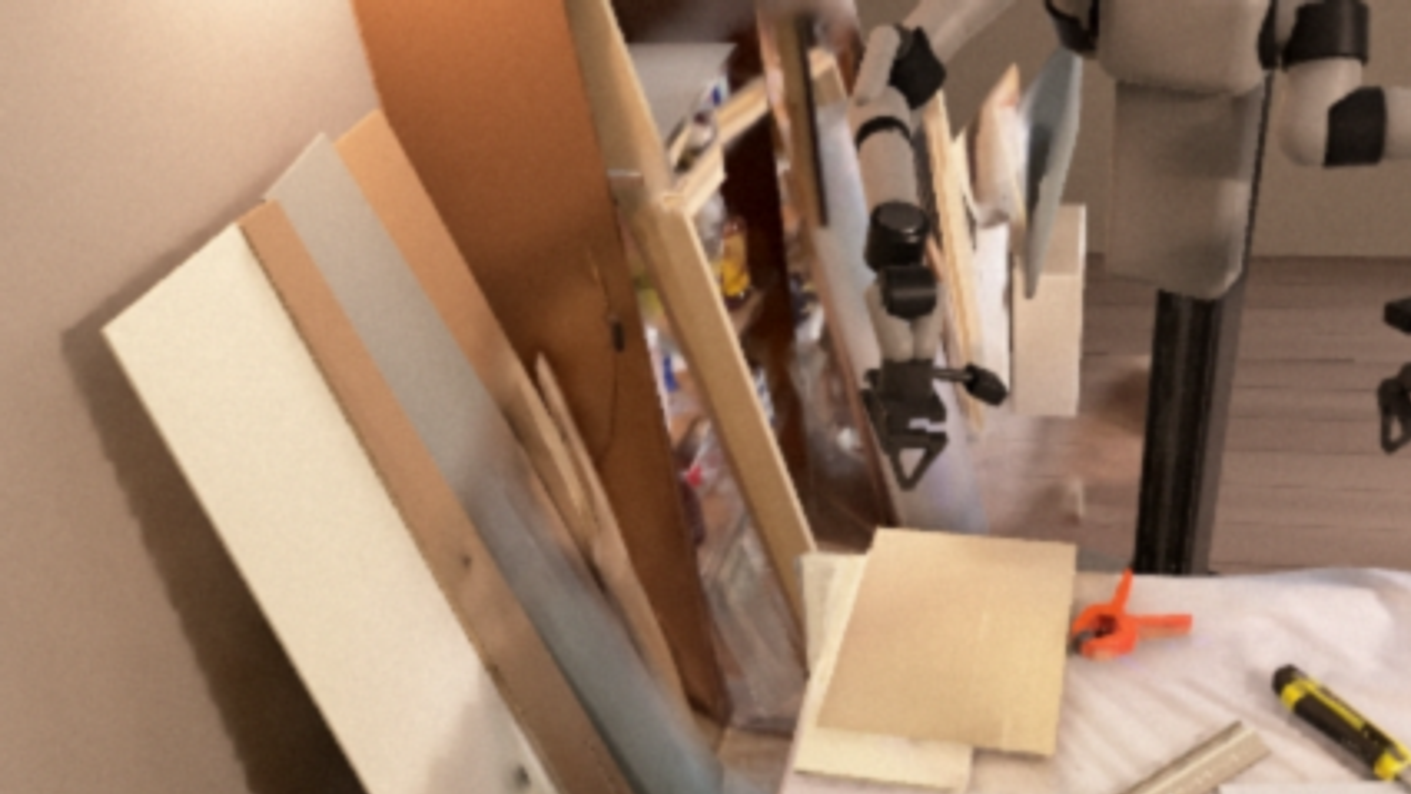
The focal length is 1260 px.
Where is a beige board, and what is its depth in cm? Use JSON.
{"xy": [901, 672], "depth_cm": 116.4}
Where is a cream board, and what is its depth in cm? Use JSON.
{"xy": [851, 759], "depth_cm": 109.0}
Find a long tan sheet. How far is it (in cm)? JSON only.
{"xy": [649, 622], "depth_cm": 210.1}
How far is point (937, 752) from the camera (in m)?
1.09
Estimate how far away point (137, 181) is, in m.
1.27
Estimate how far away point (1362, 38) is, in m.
1.40
